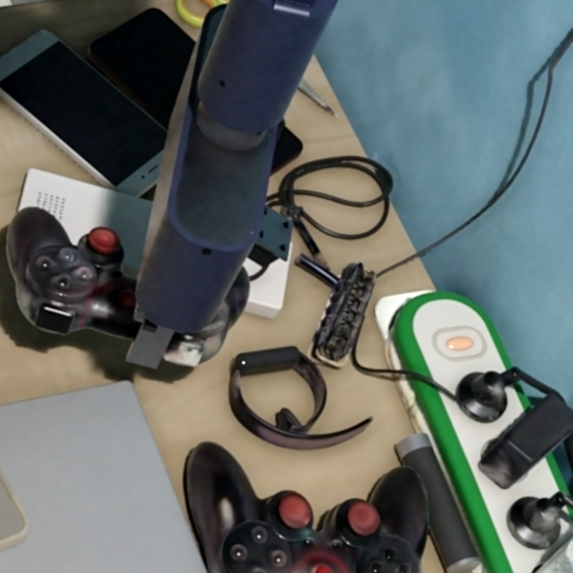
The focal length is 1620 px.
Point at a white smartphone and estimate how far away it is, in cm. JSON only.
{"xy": [72, 86], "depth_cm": 114.0}
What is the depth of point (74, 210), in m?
1.080
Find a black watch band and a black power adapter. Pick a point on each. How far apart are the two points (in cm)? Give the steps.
Black watch band: pixel (261, 426), depth ≈ 103.3 cm
Black power adapter: pixel (529, 450), depth ≈ 99.6 cm
Difference in the image plane ≈ 16.3 cm
Depth difference = 103.3 - 99.6 = 3.7 cm
Total distance = sqrt(difference in the image plane^2 + depth difference^2) = sqrt(16.3^2 + 3.7^2) = 16.7 cm
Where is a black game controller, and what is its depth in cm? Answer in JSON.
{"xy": [75, 291], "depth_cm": 94.2}
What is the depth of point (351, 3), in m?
1.187
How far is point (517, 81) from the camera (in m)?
1.039
